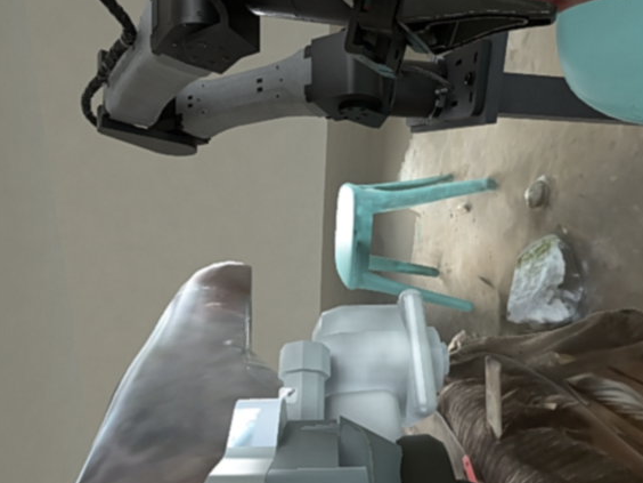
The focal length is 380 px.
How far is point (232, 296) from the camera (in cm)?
74.9
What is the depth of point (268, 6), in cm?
26.2
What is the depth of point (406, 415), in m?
0.105
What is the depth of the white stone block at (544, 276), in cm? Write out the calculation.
Real size ≈ 17.6 cm
Edges: (544, 242), (544, 323)
Apparent size = 323 - 242 = 81 px
Depth = focal length · real size / apparent size = 380 · 17.6 / 81 = 82.6 cm
